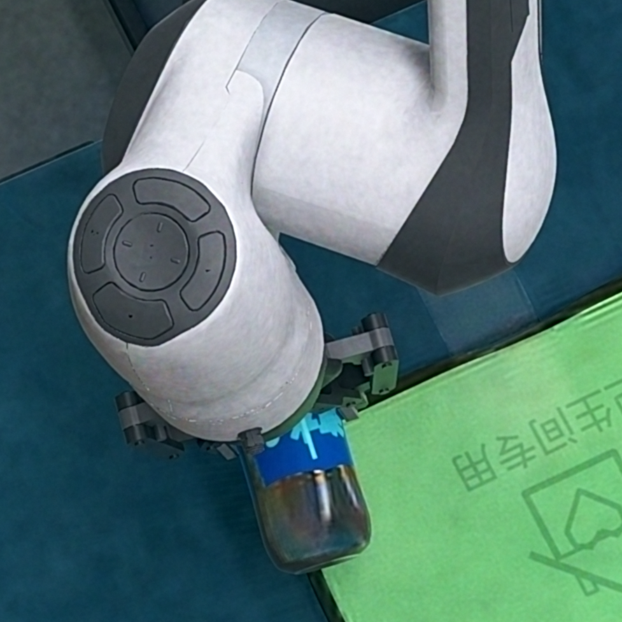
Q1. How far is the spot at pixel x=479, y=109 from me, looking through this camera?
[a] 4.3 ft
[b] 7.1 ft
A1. a

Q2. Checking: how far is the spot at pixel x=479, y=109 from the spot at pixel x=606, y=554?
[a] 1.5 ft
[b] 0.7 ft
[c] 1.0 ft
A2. a

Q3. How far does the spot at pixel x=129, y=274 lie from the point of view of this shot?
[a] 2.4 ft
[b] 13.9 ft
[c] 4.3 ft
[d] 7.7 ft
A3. c

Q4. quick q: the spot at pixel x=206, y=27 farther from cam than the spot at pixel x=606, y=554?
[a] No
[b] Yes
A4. a

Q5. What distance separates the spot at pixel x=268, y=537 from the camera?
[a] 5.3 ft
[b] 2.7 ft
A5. a

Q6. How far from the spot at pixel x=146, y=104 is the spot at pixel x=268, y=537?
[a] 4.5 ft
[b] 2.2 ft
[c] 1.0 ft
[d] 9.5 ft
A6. c

